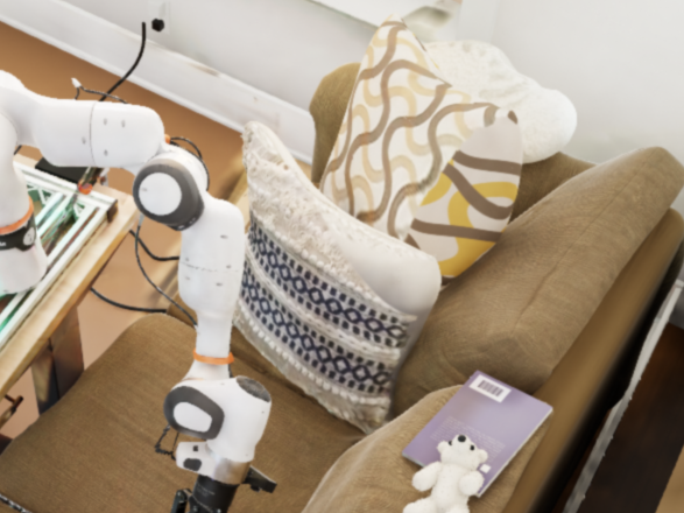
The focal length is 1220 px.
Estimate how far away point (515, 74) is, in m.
2.812
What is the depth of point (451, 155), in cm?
236.4
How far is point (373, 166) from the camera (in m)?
2.483
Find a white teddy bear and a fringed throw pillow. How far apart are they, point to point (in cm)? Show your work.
White teddy bear: pixel (449, 494), depth ≈ 193.6 cm
Fringed throw pillow: pixel (305, 297), depth ≈ 237.6 cm
Difference in the image plane ≈ 40.6 cm
Depth difference = 237.6 - 193.6 = 44.0 cm
Total distance = √(difference in the image plane² + depth difference²) = √(40.6² + 44.0²) = 59.9 cm
